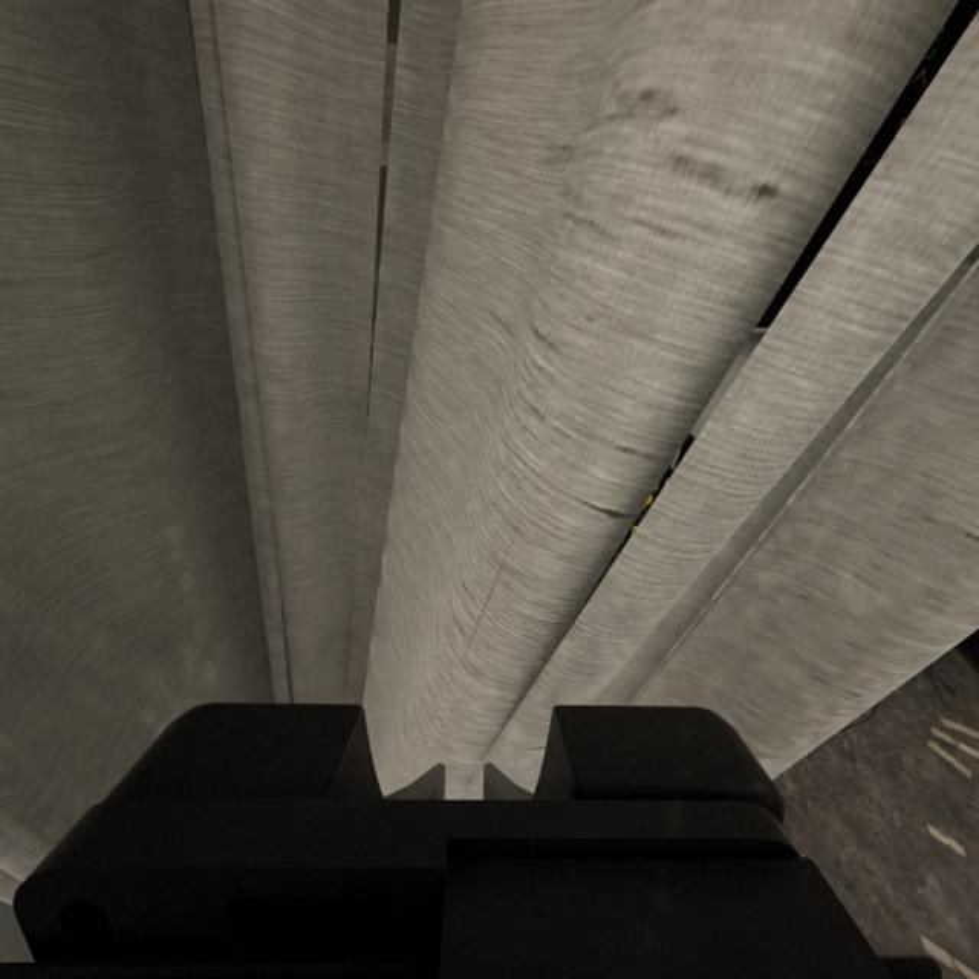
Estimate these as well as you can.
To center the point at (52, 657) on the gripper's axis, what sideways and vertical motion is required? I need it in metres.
0.277 meters to the left, 0.054 meters down.
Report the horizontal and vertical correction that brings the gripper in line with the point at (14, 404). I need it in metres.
0.240 meters to the left, 0.110 meters up.
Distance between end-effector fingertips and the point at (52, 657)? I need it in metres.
Approx. 0.313 meters.
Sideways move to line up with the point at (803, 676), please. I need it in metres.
0.153 meters to the right.
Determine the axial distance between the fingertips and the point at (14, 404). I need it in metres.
Approx. 0.124 meters.
